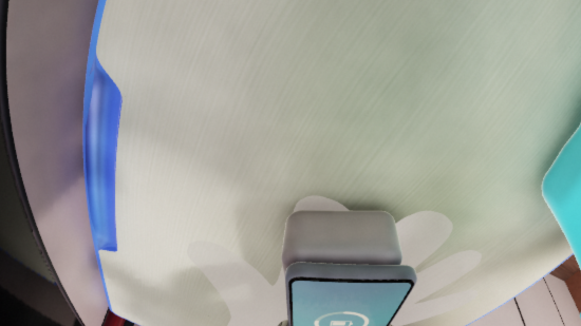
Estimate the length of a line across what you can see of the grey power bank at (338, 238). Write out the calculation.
Actual size ≈ 6.5 cm
Opposite edges: (283, 245), (397, 231)
Size in pixels = sqrt((397 - 283)^2 + (245 - 231)^2) = 115 px
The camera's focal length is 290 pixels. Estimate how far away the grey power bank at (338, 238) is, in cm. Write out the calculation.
Distance = focal length * actual size / size in pixels = 290 * 6.5 / 115 = 16.4 cm
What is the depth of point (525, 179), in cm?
16.2
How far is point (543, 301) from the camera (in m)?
1.25
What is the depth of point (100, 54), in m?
0.11
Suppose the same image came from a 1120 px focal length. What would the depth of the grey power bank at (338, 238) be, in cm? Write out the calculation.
Distance = focal length * actual size / size in pixels = 1120 * 6.5 / 115 = 63.3 cm
